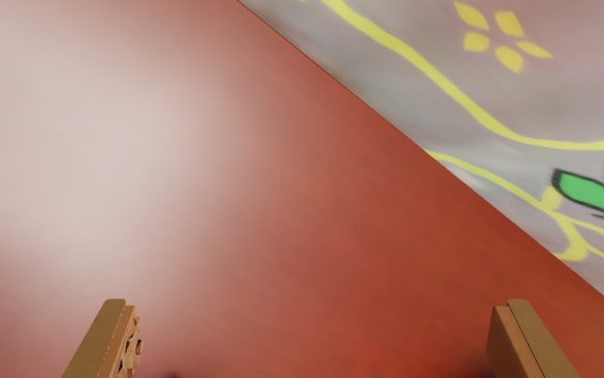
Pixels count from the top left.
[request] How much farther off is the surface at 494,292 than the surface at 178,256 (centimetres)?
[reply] 15
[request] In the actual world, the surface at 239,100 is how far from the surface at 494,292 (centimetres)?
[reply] 27
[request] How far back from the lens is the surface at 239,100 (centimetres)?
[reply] 38
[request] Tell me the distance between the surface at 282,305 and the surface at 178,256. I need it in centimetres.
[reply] 8
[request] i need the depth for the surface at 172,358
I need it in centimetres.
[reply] 37
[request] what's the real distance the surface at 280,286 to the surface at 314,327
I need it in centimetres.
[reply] 4
